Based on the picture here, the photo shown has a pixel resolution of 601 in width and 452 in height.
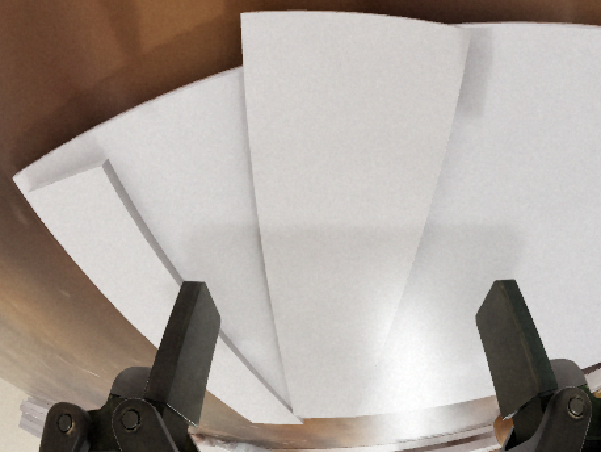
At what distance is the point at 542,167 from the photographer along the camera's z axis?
0.279 ft

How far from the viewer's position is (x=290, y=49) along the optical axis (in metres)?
0.07

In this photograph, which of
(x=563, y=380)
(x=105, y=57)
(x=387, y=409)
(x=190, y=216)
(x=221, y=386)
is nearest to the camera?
(x=563, y=380)

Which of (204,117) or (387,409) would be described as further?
(387,409)

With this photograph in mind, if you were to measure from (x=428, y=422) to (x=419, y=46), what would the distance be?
394 mm

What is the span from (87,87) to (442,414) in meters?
0.40

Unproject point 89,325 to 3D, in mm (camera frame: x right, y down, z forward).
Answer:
(-157, 72, 199)

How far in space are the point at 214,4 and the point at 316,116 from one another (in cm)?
4.3

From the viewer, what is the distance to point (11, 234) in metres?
0.14

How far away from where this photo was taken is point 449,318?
145 mm

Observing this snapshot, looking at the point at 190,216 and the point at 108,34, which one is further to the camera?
the point at 190,216

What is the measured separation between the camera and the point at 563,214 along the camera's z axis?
0.316 feet

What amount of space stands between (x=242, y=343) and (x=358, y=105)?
0.15 m

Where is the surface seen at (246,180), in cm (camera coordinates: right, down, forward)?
(-1.7, -1.4, 10.1)

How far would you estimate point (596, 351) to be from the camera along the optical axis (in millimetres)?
182

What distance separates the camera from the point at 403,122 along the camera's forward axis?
78 millimetres

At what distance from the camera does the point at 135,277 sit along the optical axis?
134 mm
